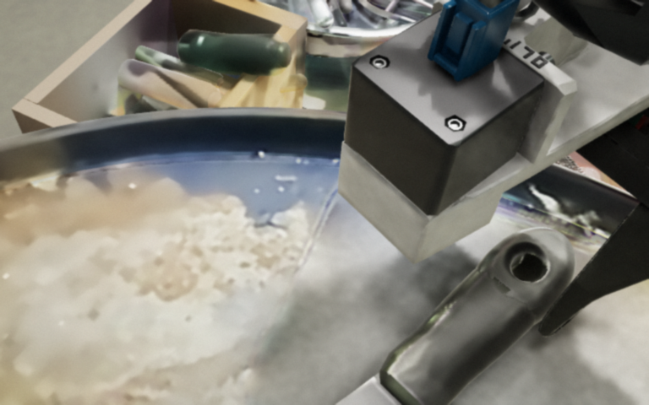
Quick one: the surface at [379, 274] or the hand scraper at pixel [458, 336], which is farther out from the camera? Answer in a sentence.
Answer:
The surface at [379, 274] is the farther one.
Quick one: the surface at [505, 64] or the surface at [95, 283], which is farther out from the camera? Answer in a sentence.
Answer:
The surface at [95, 283] is the farther one.
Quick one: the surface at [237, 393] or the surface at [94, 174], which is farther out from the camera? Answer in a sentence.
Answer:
The surface at [94, 174] is the farther one.
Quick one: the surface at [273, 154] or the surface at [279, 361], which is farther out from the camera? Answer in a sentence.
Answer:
The surface at [273, 154] is the farther one.
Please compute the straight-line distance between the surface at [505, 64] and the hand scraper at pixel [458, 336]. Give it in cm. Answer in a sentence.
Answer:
The distance is about 14.0 centimeters.
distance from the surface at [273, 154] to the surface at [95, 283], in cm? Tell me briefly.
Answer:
Approximately 9.9 centimeters.
